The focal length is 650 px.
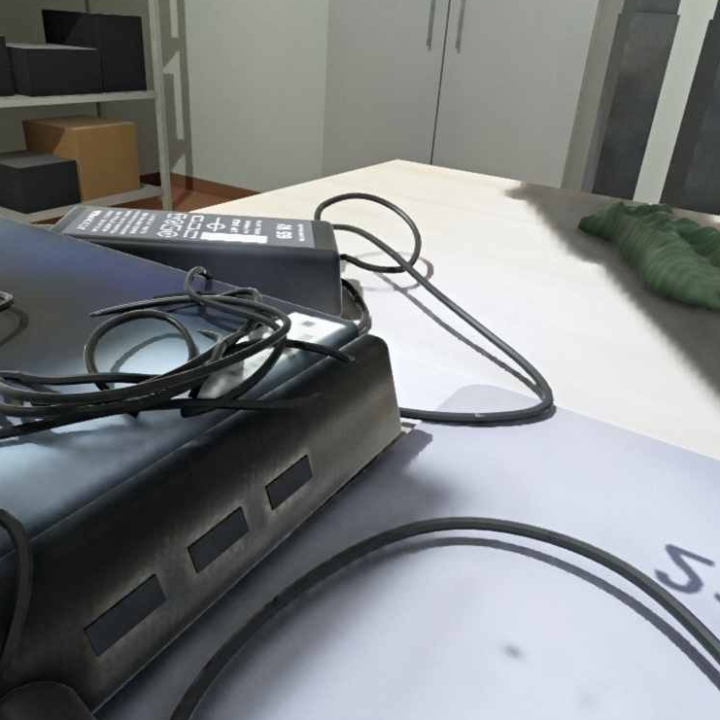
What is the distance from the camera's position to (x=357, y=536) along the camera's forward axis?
14.2cm

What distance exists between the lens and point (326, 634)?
119 mm

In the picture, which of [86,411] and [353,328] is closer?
[86,411]

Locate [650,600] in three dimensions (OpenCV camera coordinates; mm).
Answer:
(59, 49, 132)

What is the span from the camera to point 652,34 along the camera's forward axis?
25.66 inches

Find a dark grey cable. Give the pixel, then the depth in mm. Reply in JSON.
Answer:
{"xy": [485, 416], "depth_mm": 184}

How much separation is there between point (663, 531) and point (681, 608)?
40mm

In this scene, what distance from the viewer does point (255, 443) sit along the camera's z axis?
0.398ft

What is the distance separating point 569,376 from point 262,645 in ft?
0.483

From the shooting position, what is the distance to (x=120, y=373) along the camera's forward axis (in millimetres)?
115

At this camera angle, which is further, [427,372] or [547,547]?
[427,372]

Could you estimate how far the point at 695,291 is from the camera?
0.958 feet

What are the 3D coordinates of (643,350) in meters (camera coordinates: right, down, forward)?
(0.107, -0.004, 0.247)

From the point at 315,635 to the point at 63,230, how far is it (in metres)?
0.177

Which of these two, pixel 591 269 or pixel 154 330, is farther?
pixel 591 269

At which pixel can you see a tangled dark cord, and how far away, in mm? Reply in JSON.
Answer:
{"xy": [251, 317], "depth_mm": 144}

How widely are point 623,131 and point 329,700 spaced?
0.718m

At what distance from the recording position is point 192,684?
4.05 inches

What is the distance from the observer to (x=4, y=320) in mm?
151

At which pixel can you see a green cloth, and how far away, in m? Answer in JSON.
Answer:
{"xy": [658, 257], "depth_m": 0.312}
